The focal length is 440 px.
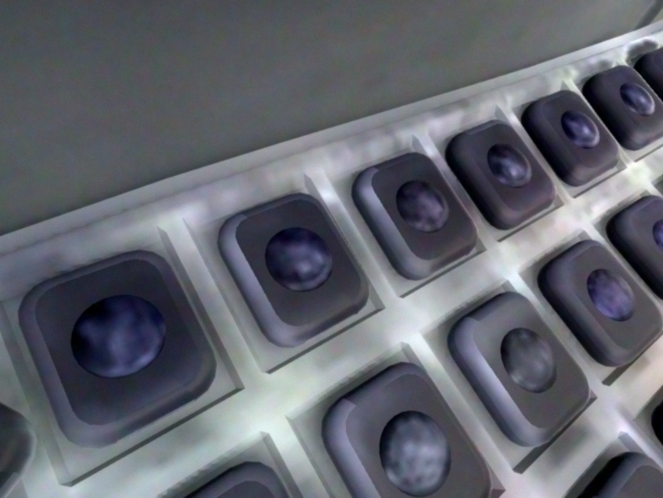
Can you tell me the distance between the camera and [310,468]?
12.7 centimetres

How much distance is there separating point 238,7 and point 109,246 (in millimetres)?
95

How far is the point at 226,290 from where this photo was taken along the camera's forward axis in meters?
0.147

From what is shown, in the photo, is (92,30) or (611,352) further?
(611,352)

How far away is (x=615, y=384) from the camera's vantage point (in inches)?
6.63

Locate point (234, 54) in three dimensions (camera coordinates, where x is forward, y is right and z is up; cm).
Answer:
(17.4, -3.8, 7.6)

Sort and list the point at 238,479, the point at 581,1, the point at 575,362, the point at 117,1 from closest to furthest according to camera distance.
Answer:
1. the point at 238,479
2. the point at 117,1
3. the point at 575,362
4. the point at 581,1

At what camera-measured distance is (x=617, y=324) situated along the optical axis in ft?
0.561

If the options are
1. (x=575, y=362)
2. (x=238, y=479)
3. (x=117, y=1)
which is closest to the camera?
(x=238, y=479)

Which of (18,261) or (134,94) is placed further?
(134,94)

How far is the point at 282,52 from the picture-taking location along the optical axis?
0.186 metres

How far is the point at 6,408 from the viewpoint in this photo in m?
0.108

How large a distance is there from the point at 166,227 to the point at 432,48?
181 millimetres

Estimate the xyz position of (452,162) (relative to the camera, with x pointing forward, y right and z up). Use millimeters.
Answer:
(193, 54, 38)

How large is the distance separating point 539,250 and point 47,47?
0.195 metres

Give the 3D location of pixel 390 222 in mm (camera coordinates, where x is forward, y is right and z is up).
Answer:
(163, 22, 10)

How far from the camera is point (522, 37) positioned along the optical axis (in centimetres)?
29.1

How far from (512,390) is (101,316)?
0.424 feet

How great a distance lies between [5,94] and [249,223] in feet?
0.273

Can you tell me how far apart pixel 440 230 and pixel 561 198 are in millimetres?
80

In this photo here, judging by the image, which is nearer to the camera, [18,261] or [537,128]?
[18,261]

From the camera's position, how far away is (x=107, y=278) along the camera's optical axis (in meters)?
0.127

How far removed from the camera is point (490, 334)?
0.506ft
